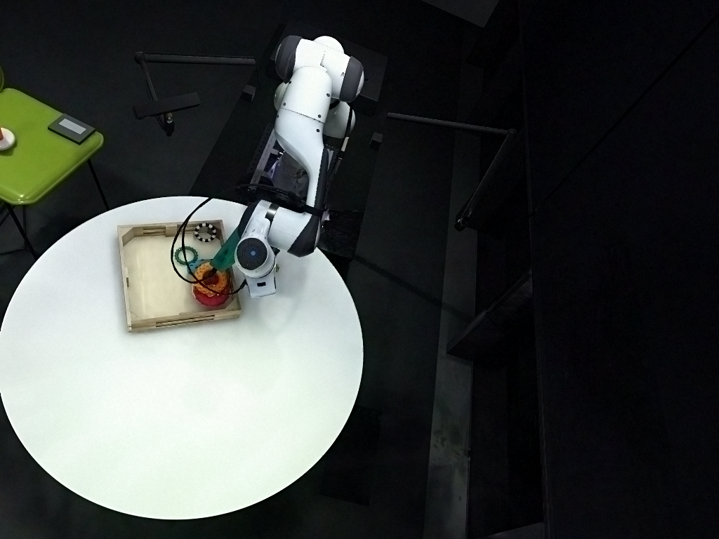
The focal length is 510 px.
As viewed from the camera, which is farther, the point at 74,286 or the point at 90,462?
the point at 74,286

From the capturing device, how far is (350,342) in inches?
59.02

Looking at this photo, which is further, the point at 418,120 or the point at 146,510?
the point at 418,120

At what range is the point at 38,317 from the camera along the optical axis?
1260 millimetres

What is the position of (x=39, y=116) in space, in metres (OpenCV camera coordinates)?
(-1.213, -0.582, 1.950)

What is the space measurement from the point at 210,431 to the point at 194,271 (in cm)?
41.9

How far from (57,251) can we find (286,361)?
0.672m

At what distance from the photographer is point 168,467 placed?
1179 mm

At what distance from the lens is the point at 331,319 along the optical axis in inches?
59.74

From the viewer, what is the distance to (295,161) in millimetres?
1672

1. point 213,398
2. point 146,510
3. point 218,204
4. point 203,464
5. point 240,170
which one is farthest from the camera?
point 240,170

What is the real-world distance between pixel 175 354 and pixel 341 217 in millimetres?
810

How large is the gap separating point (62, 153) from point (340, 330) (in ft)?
4.139

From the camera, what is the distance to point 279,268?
5.008 feet

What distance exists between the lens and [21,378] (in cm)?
117.8

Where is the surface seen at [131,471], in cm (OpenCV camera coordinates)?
(-51.0, 45.3, 115.1)

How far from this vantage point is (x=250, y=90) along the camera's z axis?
204.1cm
